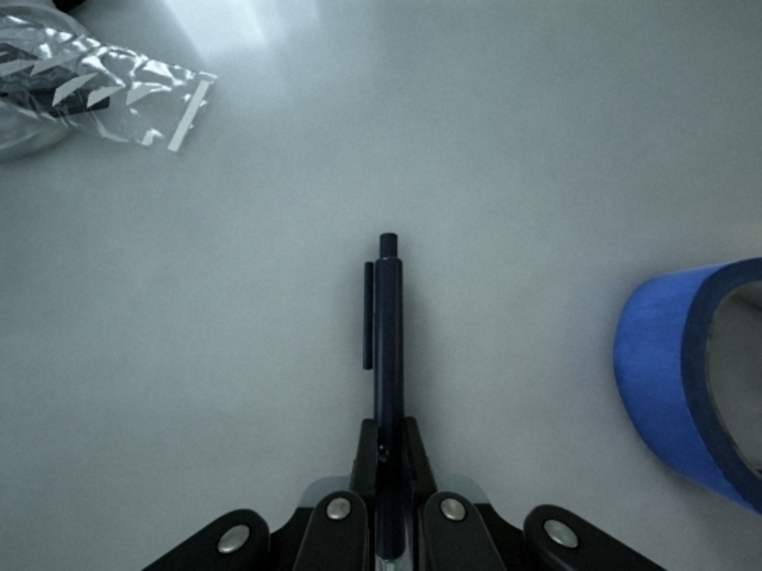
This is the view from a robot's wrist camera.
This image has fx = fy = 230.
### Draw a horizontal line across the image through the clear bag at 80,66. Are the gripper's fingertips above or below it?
Below

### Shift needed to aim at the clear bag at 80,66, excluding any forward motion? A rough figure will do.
Left: 0.15 m, up: 0.17 m

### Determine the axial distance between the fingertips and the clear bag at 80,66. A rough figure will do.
0.01 m

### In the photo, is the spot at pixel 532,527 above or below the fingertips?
Below

